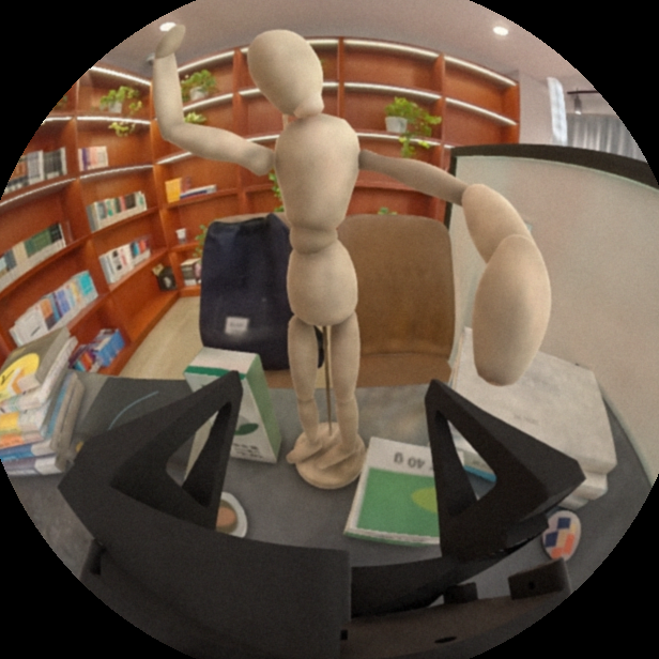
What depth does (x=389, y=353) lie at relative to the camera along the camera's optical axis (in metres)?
0.885

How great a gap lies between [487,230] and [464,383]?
0.217m

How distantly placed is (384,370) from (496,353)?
0.807 meters

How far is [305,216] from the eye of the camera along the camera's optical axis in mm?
98

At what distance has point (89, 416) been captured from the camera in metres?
0.217

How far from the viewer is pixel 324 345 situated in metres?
0.164

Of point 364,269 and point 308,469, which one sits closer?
point 308,469

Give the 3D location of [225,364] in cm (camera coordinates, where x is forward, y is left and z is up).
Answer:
(17.1, 7.8, -2.6)

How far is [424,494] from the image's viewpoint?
0.456 ft

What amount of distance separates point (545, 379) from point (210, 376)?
1.142 ft

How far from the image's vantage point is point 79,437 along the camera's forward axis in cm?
18.7

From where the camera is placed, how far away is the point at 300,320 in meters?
0.140

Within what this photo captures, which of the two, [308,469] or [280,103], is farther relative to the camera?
[308,469]

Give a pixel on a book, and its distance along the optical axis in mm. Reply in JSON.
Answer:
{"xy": [77, 397], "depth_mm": 255}

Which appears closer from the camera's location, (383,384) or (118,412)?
(118,412)

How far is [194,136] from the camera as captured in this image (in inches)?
2.99

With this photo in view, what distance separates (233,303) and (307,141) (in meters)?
0.682

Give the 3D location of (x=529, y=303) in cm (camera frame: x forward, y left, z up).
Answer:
(2.7, -2.8, 0.4)
